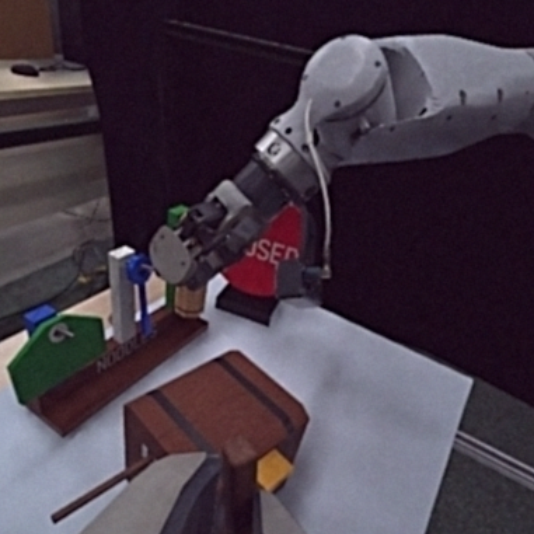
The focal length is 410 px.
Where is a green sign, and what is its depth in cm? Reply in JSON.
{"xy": [32, 359], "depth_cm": 40.1}
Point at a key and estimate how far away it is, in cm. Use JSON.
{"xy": [138, 259], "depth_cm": 46.3}
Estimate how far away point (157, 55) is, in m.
1.300
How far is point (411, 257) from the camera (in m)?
1.568
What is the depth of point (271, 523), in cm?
8.4
